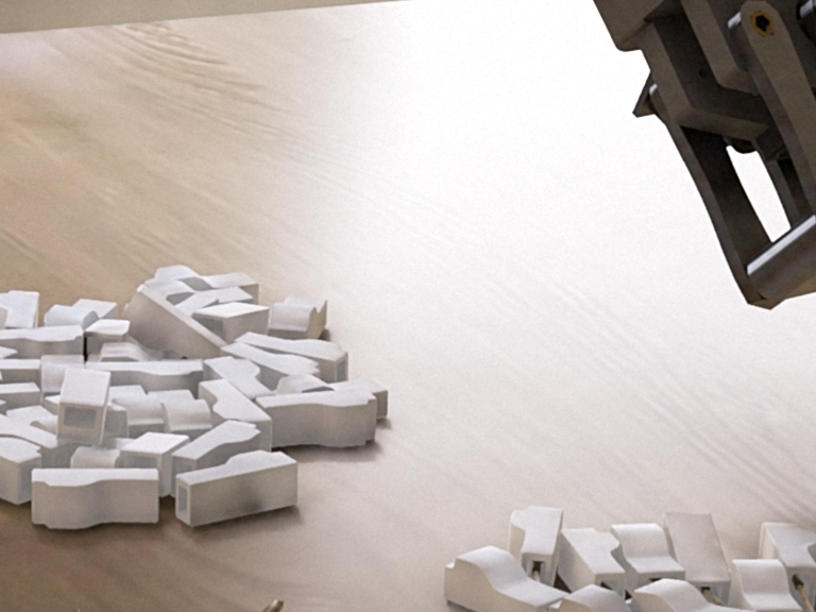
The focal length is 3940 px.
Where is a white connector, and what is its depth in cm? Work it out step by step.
Position in the image: (241, 492)
Edge pixels: (176, 499), (297, 472)
Apparent span = sqrt((297 - 176)**2 + (499 - 472)**2) = 124 px
Actual span ~ 2.7 cm
Depth = focal length * actual span / apparent span = 3940 * 2.7 / 124 = 85.8 cm
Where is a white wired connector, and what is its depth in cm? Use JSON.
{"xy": [508, 595], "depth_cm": 78.4}
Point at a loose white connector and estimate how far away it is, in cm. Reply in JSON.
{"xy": [73, 424], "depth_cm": 84.9}
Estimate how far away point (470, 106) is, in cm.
115.2
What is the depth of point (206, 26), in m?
1.235
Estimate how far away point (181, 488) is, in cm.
83.6
